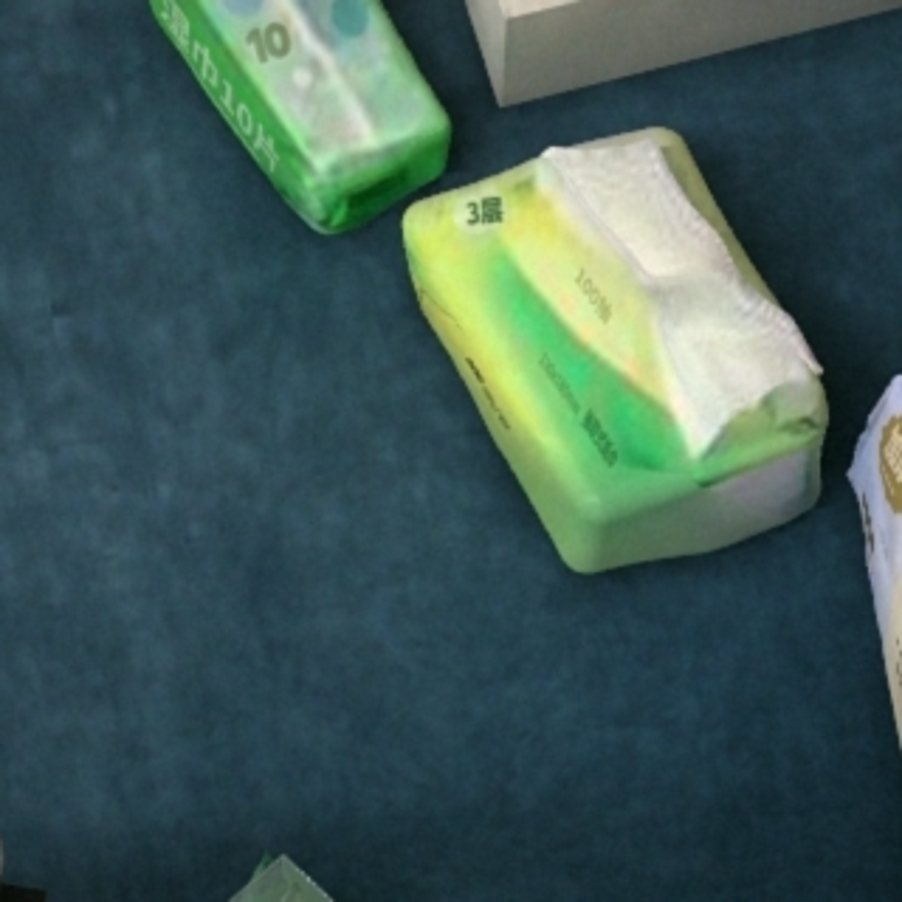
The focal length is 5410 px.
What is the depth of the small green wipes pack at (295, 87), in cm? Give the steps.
Real size ≈ 6.7 cm
Edges: (234, 129), (391, 23)
Apparent size = √((391 - 234)² + (129 - 23)²) = 189 px
Depth = focal length · real size / apparent size = 5410 · 6.7 / 189 = 191.8 cm
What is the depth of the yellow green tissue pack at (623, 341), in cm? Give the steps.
Real size ≈ 14.7 cm
Edges: (525, 163), (734, 543)
Apparent size = √((734 - 525)² + (543 - 163)²) = 434 px
Depth = focal length · real size / apparent size = 5410 · 14.7 / 434 = 183.2 cm
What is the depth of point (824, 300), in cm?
188.4
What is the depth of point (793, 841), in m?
1.80
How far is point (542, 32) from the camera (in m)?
1.88
